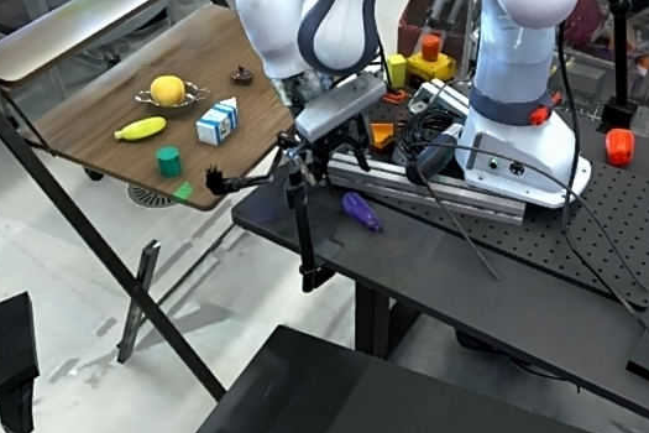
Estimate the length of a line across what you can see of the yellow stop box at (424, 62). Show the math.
True size ≈ 10.2 cm
Endpoints: (405, 61), (455, 64)
Apparent size = sqrt((455 - 405)^2 + (64 - 61)^2) = 50 px
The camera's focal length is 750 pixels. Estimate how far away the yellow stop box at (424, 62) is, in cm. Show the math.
Depth = focal length * true size / apparent size = 750 * 10.2 / 50 = 153.0 cm
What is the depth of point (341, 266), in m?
1.154
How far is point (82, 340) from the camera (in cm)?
193.1
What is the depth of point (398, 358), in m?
1.910
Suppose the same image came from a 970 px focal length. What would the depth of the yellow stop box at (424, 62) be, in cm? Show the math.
Depth = focal length * true size / apparent size = 970 * 10.2 / 50 = 197.9 cm
